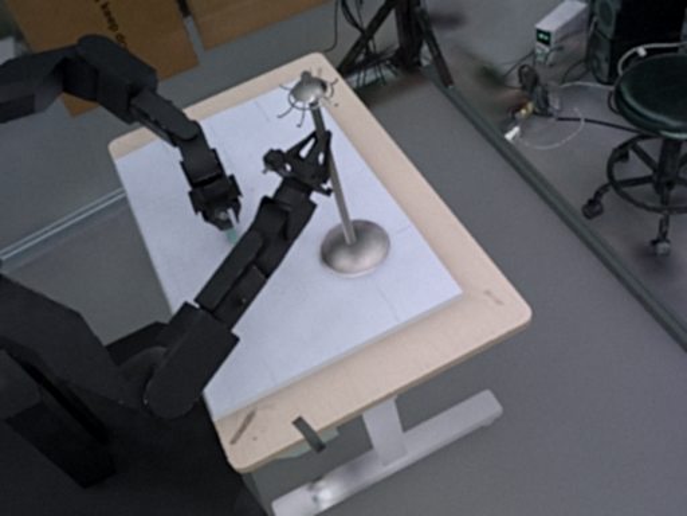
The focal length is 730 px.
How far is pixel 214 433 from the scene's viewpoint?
1726 mm

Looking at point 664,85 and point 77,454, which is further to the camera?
point 664,85

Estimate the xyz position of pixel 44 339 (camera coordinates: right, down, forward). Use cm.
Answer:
(-41.8, 11.4, 102.9)

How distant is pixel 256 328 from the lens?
1396mm

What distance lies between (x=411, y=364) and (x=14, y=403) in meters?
0.766

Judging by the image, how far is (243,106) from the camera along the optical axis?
1.831 meters

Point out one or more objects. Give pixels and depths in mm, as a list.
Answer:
- black stool (660,109): 1841 mm
- metal utensil stand (350,251): 1445 mm
- power supply (552,36): 2593 mm

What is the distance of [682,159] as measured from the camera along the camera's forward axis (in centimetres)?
215.8

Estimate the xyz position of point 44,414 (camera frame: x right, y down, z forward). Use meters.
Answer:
(-0.596, 0.312, 1.466)

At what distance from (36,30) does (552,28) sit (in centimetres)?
188.9

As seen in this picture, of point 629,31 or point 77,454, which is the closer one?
point 77,454

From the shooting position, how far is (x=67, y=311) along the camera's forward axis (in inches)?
41.55

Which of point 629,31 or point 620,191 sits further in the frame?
point 629,31

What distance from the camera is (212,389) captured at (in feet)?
4.360

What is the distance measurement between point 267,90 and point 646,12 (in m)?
1.315

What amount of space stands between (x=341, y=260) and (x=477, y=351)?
319mm

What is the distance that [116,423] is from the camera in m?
1.791

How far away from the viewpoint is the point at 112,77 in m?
1.406
